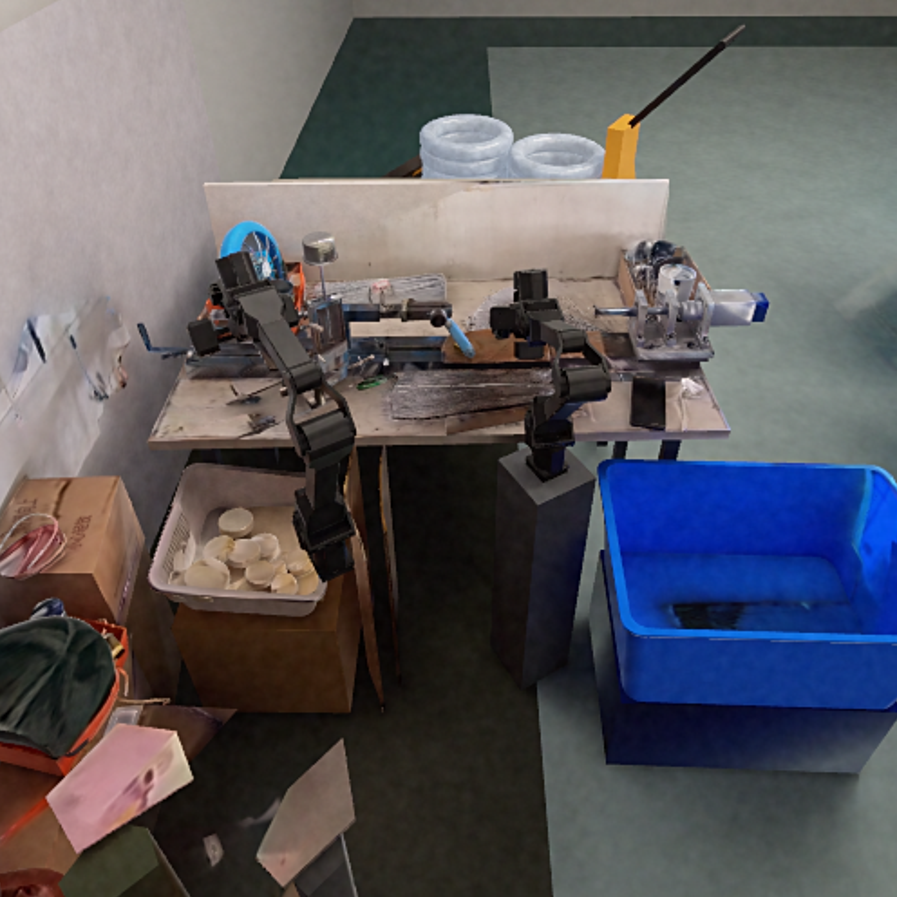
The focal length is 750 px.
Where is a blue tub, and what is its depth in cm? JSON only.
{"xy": [796, 621], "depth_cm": 168.3}
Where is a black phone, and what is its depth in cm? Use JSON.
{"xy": [653, 396], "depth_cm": 165.1}
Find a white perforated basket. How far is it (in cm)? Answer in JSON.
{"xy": [178, 550], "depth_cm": 159.8}
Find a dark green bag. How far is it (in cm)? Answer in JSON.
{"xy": [8, 668], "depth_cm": 118.2}
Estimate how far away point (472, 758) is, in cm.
171.7
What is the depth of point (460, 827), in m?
1.605
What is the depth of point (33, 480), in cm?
156.3
